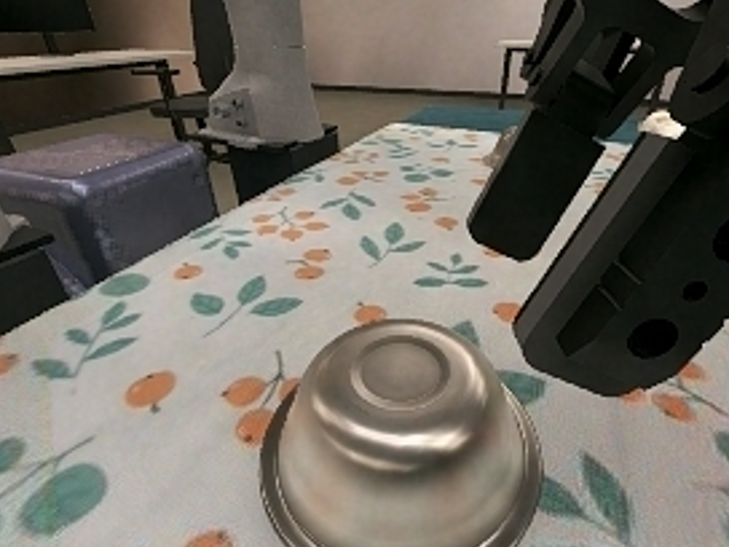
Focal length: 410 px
Q: Along the camera's optical axis, how much farther is point (127, 435) than the steel bowl at pixel (406, 408), in cm?
A: Approximately 5.6 cm
Q: Along the camera's optical axis, how much farther is point (73, 411) than point (599, 510), in cm?
A: Approximately 7.1 cm
Q: Along the camera's optical axis, how much farther is point (148, 280) than point (108, 414), in cm?
A: Approximately 11.2 cm
Q: quick q: point (719, 534) under 40 cm from the cam?
A: Yes
Q: What's the as-the-crow-flies distance from point (73, 411) to the steel bowl at pixel (406, 408), in cm?
A: Approximately 18.4 cm
Q: How far does point (320, 449) lie from the point of view of this shot, in cm?
A: Approximately 15.7 cm
